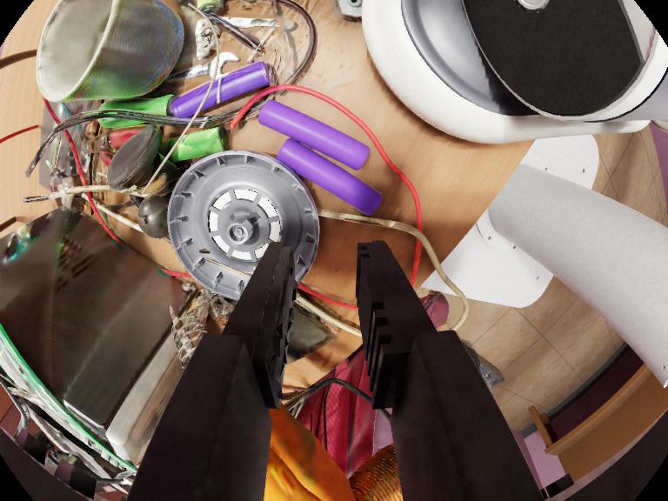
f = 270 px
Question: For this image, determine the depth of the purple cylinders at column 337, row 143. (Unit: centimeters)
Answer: The camera is 14.4 cm from the purple cylinders at column 337, row 143.

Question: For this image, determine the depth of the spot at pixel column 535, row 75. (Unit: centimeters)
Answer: The camera is 6.4 cm from the spot at pixel column 535, row 75.

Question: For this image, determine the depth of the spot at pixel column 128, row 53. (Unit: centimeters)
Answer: The camera is 8.3 cm from the spot at pixel column 128, row 53.

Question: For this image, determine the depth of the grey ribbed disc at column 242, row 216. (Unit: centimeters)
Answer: The camera is 16.6 cm from the grey ribbed disc at column 242, row 216.

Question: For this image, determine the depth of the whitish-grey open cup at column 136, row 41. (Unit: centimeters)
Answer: The camera is 8.3 cm from the whitish-grey open cup at column 136, row 41.

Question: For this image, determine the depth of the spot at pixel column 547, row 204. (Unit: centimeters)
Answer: The camera is 34.3 cm from the spot at pixel column 547, row 204.

